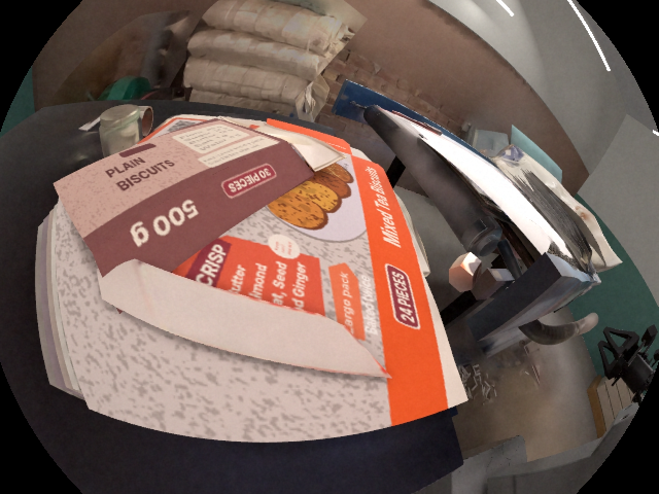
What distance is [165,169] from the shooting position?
0.712ft

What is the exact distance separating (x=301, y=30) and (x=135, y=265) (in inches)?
47.85

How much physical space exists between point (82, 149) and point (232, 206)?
63.0cm

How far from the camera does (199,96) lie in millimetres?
961

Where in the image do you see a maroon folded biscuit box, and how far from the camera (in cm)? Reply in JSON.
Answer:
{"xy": [153, 191], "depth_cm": 18.9}

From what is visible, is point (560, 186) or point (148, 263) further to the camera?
point (560, 186)

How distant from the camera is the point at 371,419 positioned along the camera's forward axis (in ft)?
0.45

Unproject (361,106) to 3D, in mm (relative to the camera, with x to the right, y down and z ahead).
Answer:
(124, -537, 807)

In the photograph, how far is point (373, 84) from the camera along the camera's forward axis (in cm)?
151.5

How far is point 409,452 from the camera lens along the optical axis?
22.5 cm

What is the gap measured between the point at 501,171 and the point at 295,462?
1560mm

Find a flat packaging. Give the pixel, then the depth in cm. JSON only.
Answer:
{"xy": [301, 328], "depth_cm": 16.9}

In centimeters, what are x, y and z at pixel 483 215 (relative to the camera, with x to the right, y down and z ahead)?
(26.1, -5.3, 34.8)

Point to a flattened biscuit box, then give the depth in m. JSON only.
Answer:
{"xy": [366, 266], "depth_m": 0.242}

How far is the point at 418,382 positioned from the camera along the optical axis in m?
0.17

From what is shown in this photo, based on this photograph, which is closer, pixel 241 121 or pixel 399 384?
pixel 399 384

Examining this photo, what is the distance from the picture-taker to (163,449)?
0.14 m

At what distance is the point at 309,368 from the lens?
0.15 metres

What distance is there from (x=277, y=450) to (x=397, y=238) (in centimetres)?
29.1
